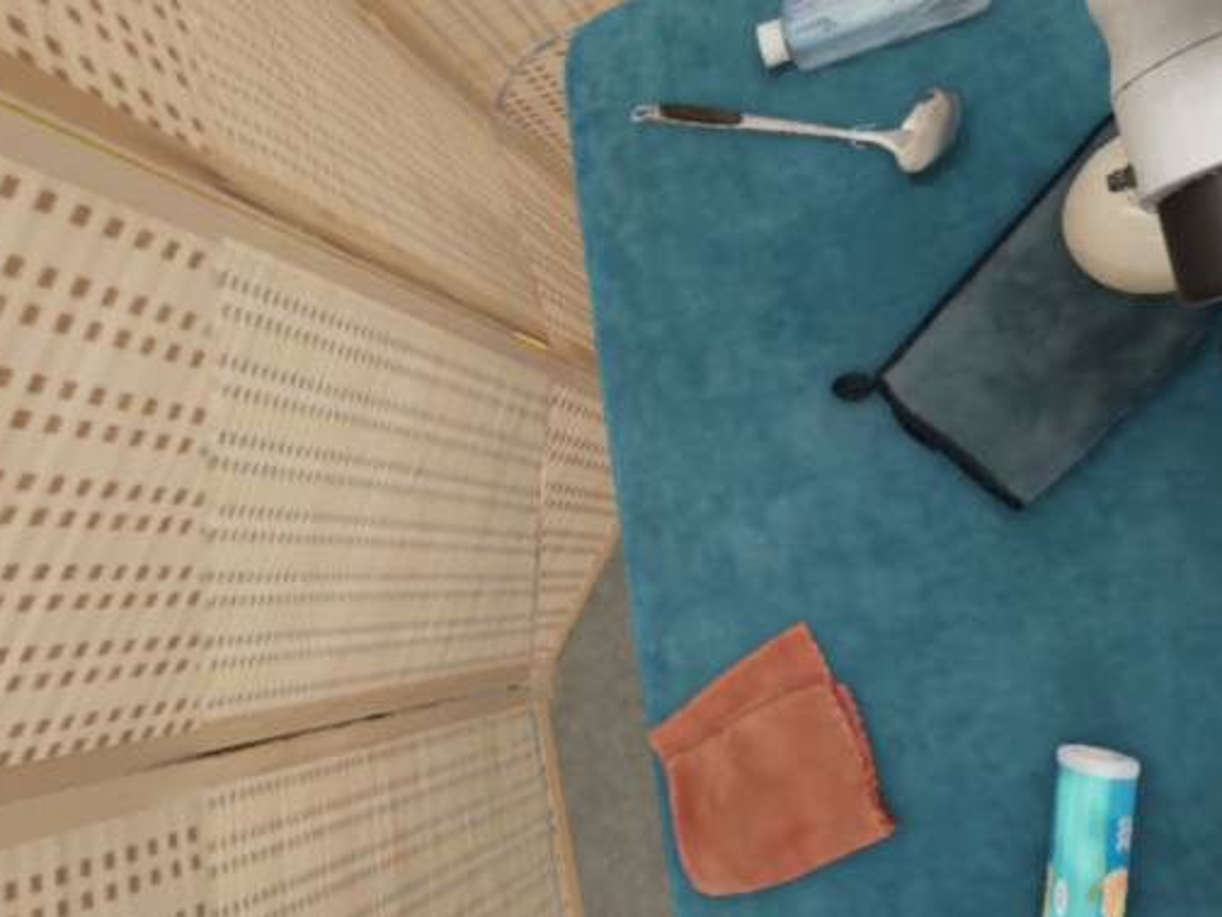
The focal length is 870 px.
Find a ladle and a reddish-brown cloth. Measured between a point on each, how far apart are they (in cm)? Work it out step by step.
Ladle: pixel (939, 110), depth ≈ 68.9 cm
Reddish-brown cloth: pixel (752, 784), depth ≈ 66.9 cm
Gap across the image ≈ 54.5 cm
Depth gap = 68.9 − 66.9 = 2.0 cm
Distance = √(gap across the image² + depth gap²) = √(54.5² + 2.0²) = 54.5 cm
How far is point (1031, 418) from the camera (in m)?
0.638
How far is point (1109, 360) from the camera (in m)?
0.625
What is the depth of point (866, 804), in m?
0.641
